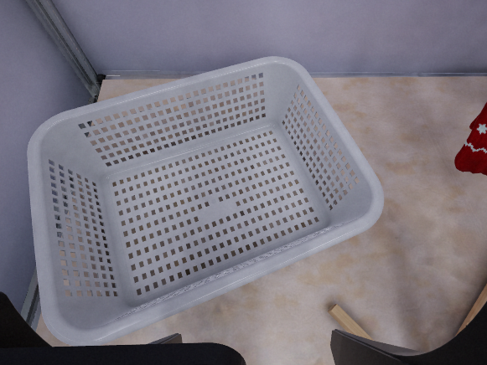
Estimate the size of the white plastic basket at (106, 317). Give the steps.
Real size ≈ 35.4 cm
Edge pixels: (34, 248), (340, 120)
Size in the image = √((340 - 34)² + (248 - 120)²) = 332 px
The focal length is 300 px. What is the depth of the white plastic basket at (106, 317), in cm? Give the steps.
Distance from the camera = focal length × real size / size in the image = 300 × 35.4 / 332 = 32.0 cm
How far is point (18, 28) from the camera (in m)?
0.412
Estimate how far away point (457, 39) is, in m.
0.506
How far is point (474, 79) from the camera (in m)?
0.555
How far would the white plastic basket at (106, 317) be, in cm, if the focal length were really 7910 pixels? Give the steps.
Distance from the camera = focal length × real size / size in the image = 7910 × 35.4 / 332 = 843.4 cm
